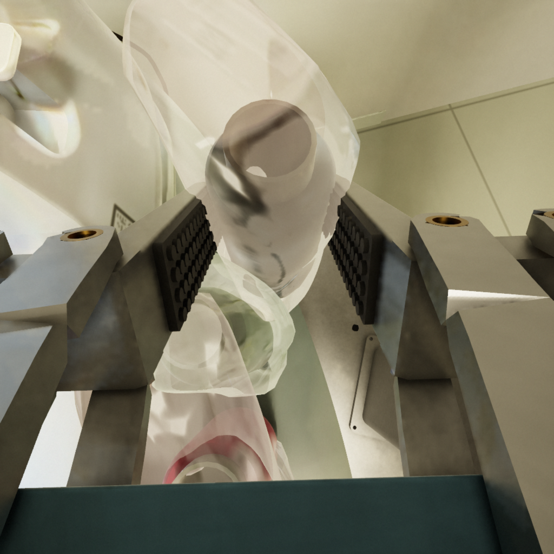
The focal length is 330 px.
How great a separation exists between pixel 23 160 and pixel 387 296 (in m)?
0.141

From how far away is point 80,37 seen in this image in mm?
162

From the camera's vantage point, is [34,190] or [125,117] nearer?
[34,190]

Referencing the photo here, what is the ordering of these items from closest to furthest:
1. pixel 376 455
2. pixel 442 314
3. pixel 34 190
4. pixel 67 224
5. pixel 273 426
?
pixel 442 314 < pixel 34 190 < pixel 67 224 < pixel 273 426 < pixel 376 455

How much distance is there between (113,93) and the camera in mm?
182

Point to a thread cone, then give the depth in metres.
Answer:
[250, 116], 0.086 metres

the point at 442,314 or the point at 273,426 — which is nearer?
the point at 442,314

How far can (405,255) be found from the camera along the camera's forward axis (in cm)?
5.2

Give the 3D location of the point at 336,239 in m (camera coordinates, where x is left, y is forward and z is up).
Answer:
(-0.017, 0.097, 0.011)

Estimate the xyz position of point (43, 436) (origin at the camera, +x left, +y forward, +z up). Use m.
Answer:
(0.104, 0.148, -0.071)

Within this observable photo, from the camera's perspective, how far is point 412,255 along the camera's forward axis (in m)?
0.051

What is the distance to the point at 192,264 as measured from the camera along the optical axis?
8.3cm

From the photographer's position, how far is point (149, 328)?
60 mm

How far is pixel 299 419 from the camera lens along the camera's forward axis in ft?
0.748

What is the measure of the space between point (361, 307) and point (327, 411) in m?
0.181

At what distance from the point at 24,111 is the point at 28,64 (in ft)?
0.078

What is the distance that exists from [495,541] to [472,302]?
19 millimetres

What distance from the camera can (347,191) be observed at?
9.5 cm
